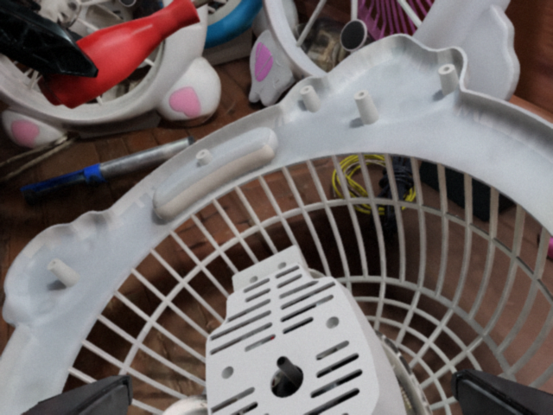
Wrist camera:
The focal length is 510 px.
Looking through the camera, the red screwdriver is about 0.31 metres away.
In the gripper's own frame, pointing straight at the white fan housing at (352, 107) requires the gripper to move up.
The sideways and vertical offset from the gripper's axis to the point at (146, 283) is 0.07 metres to the left and 0.06 metres down.
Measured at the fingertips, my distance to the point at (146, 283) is 0.19 metres.
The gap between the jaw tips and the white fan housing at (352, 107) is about 0.20 metres.
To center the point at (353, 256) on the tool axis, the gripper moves 0.05 metres to the right and 0.07 metres down.
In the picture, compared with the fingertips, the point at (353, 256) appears higher.
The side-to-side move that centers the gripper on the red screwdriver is 0.10 metres to the left.
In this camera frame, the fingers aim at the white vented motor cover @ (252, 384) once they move down.
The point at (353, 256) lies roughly 0.26 metres from the fingertips.
